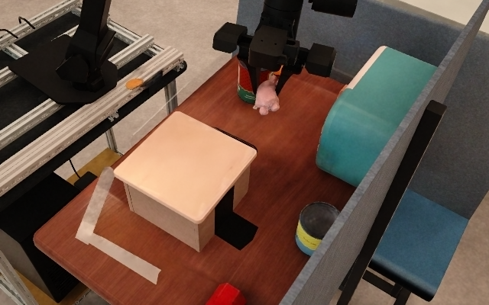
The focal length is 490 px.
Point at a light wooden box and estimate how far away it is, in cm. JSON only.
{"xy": [162, 183], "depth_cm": 68.4}
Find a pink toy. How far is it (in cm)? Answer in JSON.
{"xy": [267, 94], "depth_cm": 77.1}
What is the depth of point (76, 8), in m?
1.126
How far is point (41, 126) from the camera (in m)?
0.916
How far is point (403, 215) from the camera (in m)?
1.025
